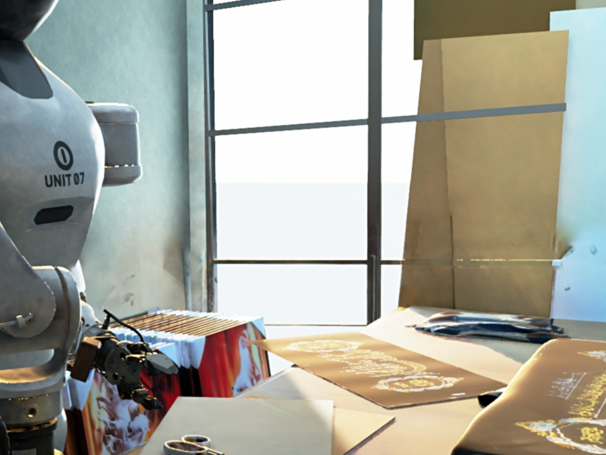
### The scissors at <202, 450> and the flat ornamental rectangle at <391, 385>: which of them is farther from the lens? Tell me briefly.
That's the flat ornamental rectangle.

### what's the real distance the flat ornamental rectangle at <391, 385> to point <93, 443>
Tell me briefly.
Around 0.65 m, point to point.

### If I'm looking through this camera, how far away is point <93, 443>? Tell me briefly.
Looks like 1.87 m.

